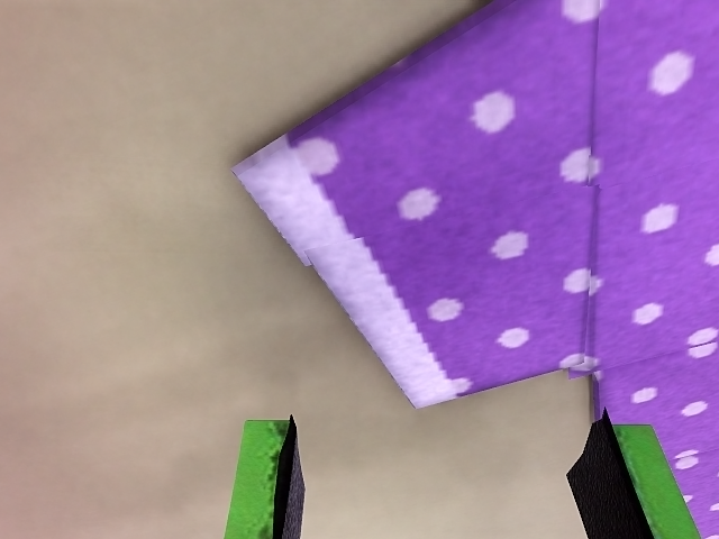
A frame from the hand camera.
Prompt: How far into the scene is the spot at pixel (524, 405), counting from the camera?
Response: 20.0 cm

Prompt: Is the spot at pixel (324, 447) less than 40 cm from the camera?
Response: yes

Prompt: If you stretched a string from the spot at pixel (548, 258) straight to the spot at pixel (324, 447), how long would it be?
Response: 10.6 cm

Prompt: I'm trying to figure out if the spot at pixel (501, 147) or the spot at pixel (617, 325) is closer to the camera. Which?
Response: the spot at pixel (501, 147)

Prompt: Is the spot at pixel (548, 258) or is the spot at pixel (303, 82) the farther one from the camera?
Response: the spot at pixel (548, 258)

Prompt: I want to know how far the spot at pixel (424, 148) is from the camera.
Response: 12.0 cm

